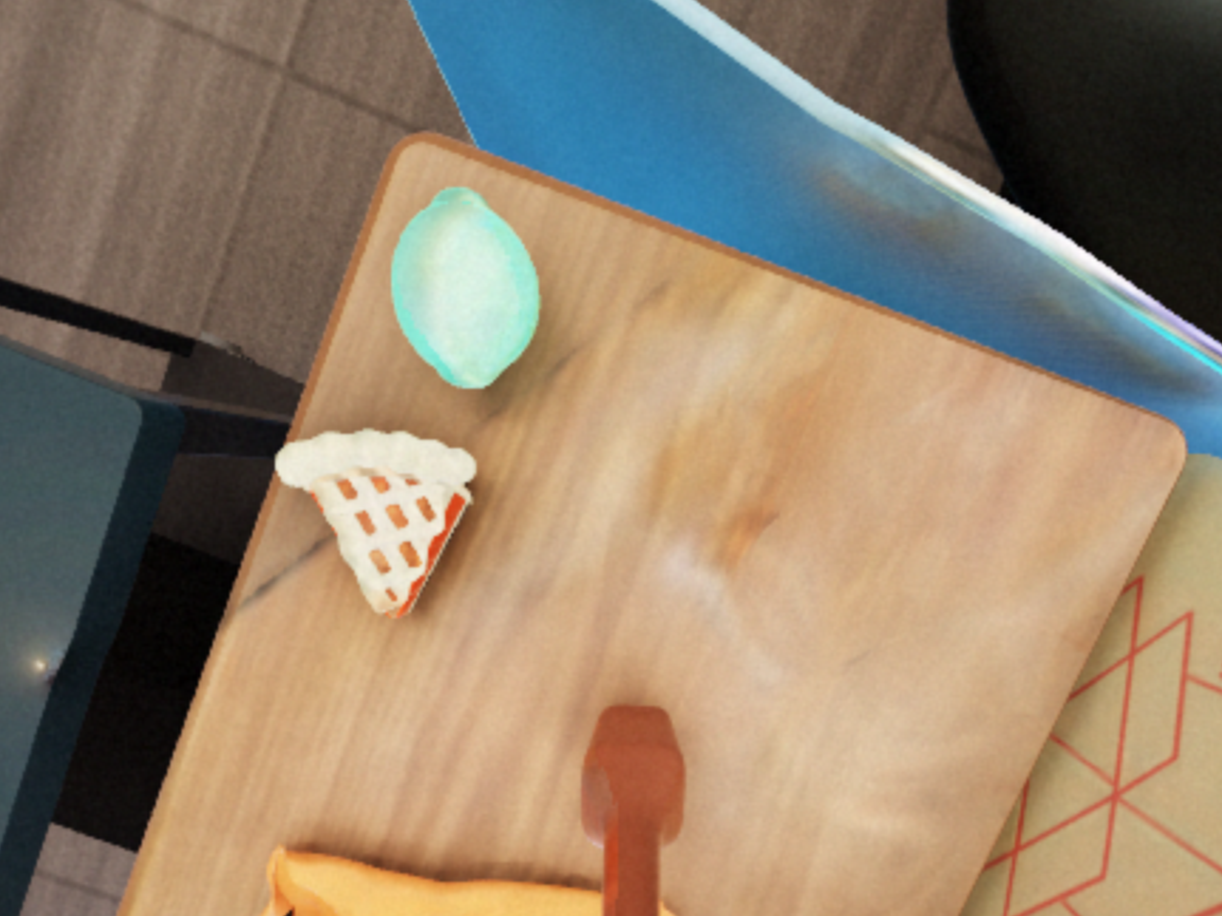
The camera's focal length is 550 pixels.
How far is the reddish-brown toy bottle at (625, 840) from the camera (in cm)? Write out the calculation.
True span ≈ 2.7 cm
Endpoints: (590, 840), (674, 840)
Span in the image = 674 − 590 = 84 px
Distance = focal length × true span ÷ span in the image = 550 × 2.7 ÷ 84 = 17.7 cm
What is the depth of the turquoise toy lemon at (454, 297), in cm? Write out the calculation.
True span ≈ 4.7 cm
Endpoints: (411, 341), (517, 235)
Span in the image = √((517 − 411)² + (341 − 235)²) = 150 px
Distance = focal length × true span ÷ span in the image = 550 × 4.7 ÷ 150 = 17.2 cm
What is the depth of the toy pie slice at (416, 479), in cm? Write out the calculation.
True span ≈ 5.6 cm
Endpoints: (337, 535), (461, 448)
Span in the image = √((461 − 337)² + (535 − 448)²) = 151 px
Distance = focal length × true span ÷ span in the image = 550 × 5.6 ÷ 151 = 20.4 cm
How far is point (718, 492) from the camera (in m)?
0.22
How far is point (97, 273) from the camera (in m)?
0.92
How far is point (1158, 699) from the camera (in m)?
0.20
